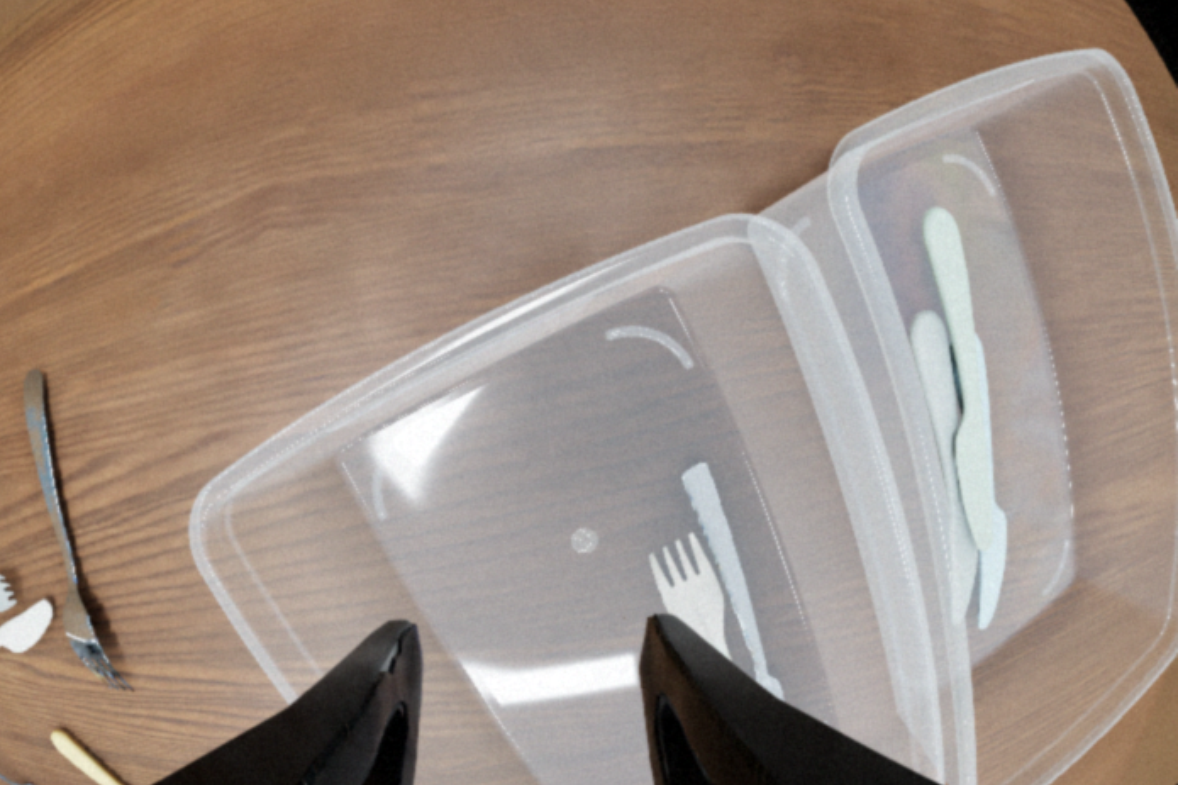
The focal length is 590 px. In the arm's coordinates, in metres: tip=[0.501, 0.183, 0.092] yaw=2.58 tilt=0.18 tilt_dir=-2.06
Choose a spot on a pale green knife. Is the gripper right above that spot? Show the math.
Pale green knife: at (956, 287)
Where the gripper would land: (527, 456)
Offset right in the image ≈ 0.191 m
Offset up in the image ≈ 0.075 m
Image right, in the arm's axes = (cos(yaw), sin(yaw)) = (cos(2.58), sin(2.58)) = (-0.846, 0.533)
Image up, in the arm's axes = (-sin(yaw), cos(yaw)) = (-0.533, -0.846)
Move = offset right × image right + offset up × image up = 0.191 × (-0.846, 0.533) + 0.075 × (-0.533, -0.846) = (-0.202, 0.038) m
Target = tip + move = (0.501, 0.183) + (-0.202, 0.038) = (0.299, 0.221) m
Length of the move = √((-0.202)² + 0.038²) = 0.206 m
Lined up (within 0.02 m)? 0.206 ≥ 0.02, so no
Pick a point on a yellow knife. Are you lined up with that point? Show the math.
Yellow knife: at (61, 741)
Where the gripper would land: (527, 456)
Offset right in the image ≈ -0.315 m
Offset up in the image ≈ -0.197 m
Image right, in the arm's axes = (cos(yaw), sin(yaw)) = (cos(2.58), sin(2.58)) = (-0.846, 0.533)
Image up, in the arm's axes = (-sin(yaw), cos(yaw)) = (-0.533, -0.846)
Move = offset right × image right + offset up × image up = -0.315 × (-0.846, 0.533) + (-0.197) × (-0.533, -0.846) = (0.371, -0.001) m
Target = tip + move = (0.501, 0.183) + (0.371, -0.001) = (0.872, 0.182) m
Length of the move = √(0.371² + (-0.001)²) = 0.371 m
Lined up (within 0.02 m)? 0.371 ≥ 0.02, so no
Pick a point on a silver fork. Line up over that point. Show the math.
Silver fork: at (82, 645)
Where the gripper would land: (527, 456)
Offset right in the image ≈ -0.246 m
Offset up in the image ≈ -0.104 m
Image right, in the arm's axes = (cos(yaw), sin(yaw)) = (cos(2.58), sin(2.58)) = (-0.846, 0.533)
Image up, in the arm's axes = (-sin(yaw), cos(yaw)) = (-0.533, -0.846)
Move = offset right × image right + offset up × image up = -0.246 × (-0.846, 0.533) + (-0.104) × (-0.533, -0.846) = (0.264, -0.043) m
Target = tip + move = (0.501, 0.183) + (0.264, -0.043) = (0.765, 0.140) m
Length of the move = √(0.264² + (-0.043)²) = 0.267 m
Already lined up (within 0.02 m)? 0.267 ≥ 0.02, so no
